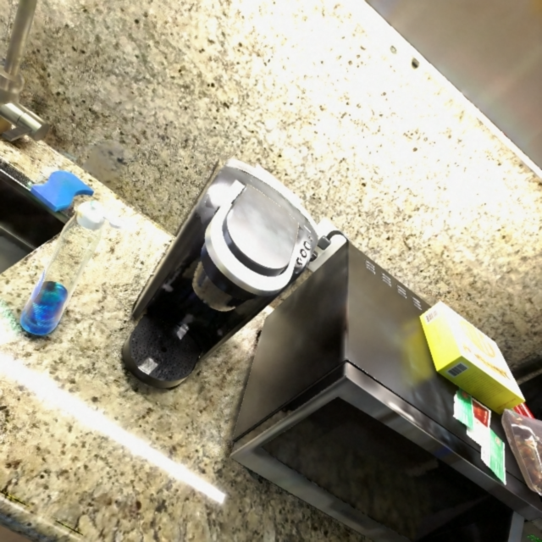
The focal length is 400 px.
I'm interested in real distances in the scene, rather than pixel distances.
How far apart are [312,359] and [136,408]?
0.911ft

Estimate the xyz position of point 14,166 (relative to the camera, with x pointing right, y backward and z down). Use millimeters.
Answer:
(-494, -770, -202)

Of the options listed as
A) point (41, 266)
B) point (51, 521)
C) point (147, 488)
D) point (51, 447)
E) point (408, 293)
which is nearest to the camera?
point (51, 521)

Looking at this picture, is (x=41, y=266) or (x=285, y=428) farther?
(x=41, y=266)

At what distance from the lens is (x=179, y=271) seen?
0.63m

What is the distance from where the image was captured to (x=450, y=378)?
0.63 m

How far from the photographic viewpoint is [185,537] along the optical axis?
1.753 ft

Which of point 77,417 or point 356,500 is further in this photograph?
point 356,500

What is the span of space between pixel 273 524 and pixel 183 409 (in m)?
0.23

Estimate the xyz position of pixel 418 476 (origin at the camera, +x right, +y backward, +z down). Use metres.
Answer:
(0.207, -0.559, 0.287)

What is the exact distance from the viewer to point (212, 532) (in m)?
0.56

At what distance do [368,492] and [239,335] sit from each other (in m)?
0.38

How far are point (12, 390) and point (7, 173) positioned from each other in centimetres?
43.7

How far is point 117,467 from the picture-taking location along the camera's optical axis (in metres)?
0.54

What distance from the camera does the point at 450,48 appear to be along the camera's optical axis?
38.9 centimetres

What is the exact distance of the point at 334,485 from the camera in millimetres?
608

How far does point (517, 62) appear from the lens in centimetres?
38.4
